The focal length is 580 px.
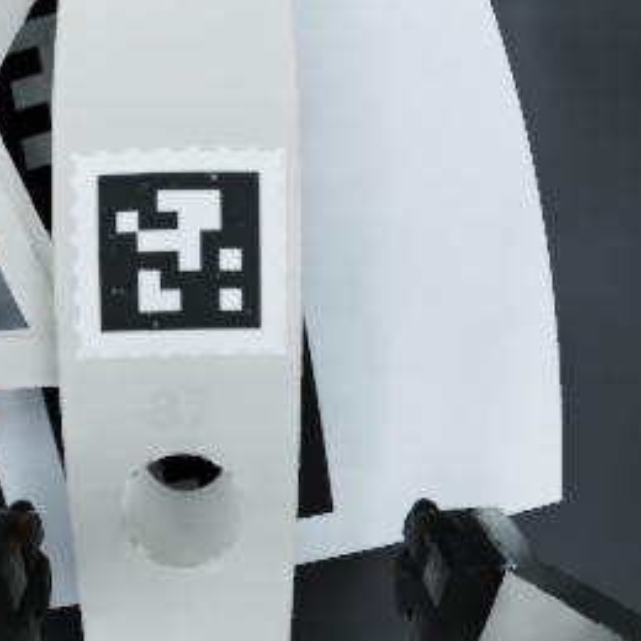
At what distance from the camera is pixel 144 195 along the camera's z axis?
0.066 m

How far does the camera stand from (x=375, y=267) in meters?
0.104

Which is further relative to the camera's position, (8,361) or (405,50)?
(405,50)

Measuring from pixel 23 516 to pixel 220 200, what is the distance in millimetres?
49

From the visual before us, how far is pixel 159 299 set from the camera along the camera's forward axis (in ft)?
0.218

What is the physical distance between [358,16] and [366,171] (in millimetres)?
32

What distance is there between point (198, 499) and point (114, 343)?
39 millimetres

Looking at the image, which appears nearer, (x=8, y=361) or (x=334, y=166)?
(x=8, y=361)

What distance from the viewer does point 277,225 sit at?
69 millimetres

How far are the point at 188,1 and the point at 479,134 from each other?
0.061 m

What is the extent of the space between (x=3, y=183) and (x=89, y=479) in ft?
0.138

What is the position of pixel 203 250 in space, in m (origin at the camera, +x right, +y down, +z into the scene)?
(-0.013, -0.009, 0.067)

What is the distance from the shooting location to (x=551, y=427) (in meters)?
0.114

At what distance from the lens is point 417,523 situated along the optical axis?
0.078m

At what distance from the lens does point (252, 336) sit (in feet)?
0.226

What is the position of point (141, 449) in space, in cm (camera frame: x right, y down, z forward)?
(-2.2, 1.6, 6.7)

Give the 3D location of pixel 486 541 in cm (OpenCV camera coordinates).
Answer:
(2.4, 2.9, 7.3)

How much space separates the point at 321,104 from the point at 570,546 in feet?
0.353

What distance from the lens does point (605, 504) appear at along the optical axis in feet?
0.400

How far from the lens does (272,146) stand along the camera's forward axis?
69 millimetres

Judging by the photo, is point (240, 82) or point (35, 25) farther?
point (35, 25)
